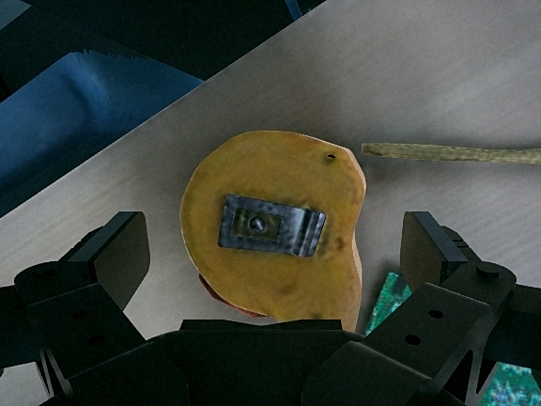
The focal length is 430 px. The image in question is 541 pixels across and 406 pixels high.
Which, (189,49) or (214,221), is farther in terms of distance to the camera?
(189,49)

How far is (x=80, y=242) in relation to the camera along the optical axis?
0.126 metres

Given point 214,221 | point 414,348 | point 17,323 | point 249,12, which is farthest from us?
point 249,12

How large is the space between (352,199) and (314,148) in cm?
2.1

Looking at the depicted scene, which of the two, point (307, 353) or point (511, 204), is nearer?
point (307, 353)

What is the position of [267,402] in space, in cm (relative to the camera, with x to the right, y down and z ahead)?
(0.0, 3.0, 6.3)

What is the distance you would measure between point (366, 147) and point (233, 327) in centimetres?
10.1

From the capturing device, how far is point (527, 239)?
165mm

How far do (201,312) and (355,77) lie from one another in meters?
0.122

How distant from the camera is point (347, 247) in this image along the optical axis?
0.144 metres

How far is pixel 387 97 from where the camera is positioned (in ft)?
0.551

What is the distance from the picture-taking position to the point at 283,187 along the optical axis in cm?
14.4

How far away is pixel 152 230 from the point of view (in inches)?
7.66

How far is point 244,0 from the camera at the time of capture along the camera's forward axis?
401mm

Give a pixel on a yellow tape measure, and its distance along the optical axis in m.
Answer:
(288, 204), 0.144 m

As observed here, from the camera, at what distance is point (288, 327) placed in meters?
0.082

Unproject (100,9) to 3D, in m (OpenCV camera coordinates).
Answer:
(-0.119, -0.136, 0.308)
